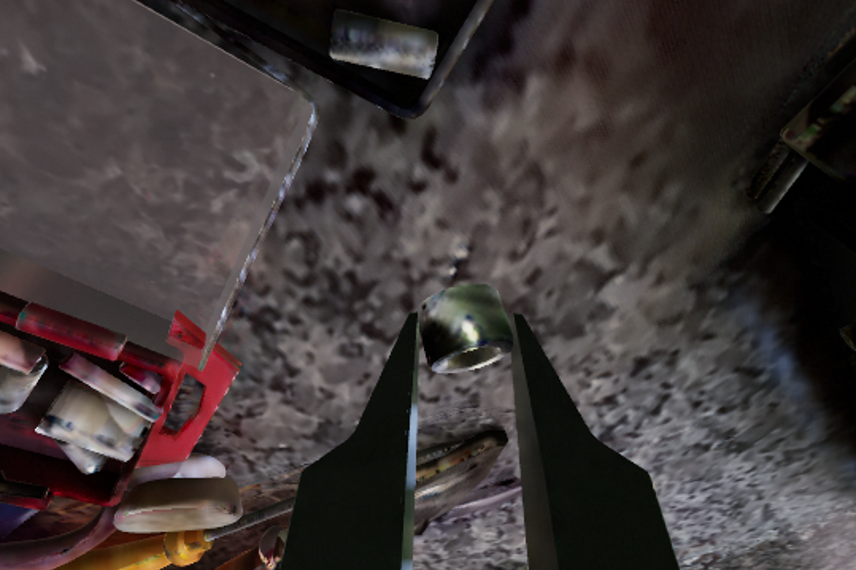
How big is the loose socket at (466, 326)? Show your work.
Actual size: about 1.5 cm
Edge pixels: (421, 338), (506, 317)
Size in the image = sqrt((506 - 421)^2 + (338 - 317)^2) = 88 px
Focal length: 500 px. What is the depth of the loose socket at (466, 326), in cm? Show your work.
Depth = focal length * actual size / size in the image = 500 * 1.5 / 88 = 8.5 cm
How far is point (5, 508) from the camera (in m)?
0.205
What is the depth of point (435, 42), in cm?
9.7
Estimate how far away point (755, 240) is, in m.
0.164
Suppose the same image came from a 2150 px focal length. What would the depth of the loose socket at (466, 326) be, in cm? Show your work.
Depth = focal length * actual size / size in the image = 2150 * 1.5 / 88 = 36.6 cm
